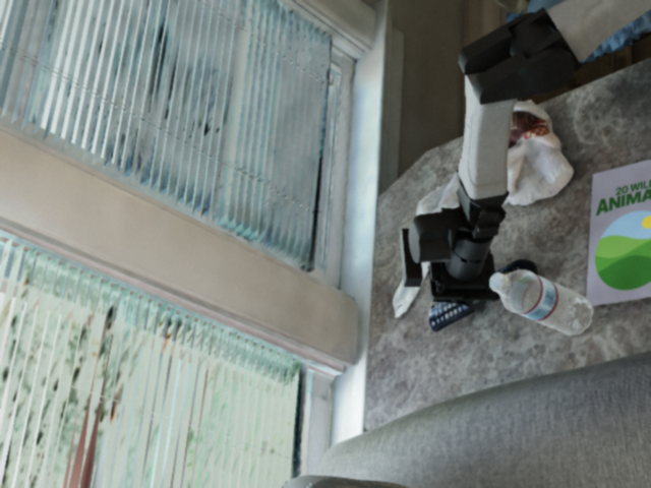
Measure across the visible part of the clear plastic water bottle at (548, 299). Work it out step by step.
Actual size: about 6.3 cm
Edges: (538, 323), (555, 283)
Size in the image = sqrt((555 - 538)^2 + (323 - 283)^2) = 43 px
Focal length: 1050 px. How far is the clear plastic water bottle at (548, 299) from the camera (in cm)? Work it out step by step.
Distance from the camera = focal length * actual size / size in the image = 1050 * 6.3 / 43 = 153.8 cm
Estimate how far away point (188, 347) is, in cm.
173.8
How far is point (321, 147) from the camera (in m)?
2.096
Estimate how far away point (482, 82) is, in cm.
130.8
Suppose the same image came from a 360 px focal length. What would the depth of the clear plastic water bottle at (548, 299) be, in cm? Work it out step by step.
Distance from the camera = focal length * actual size / size in the image = 360 * 6.3 / 43 = 52.7 cm
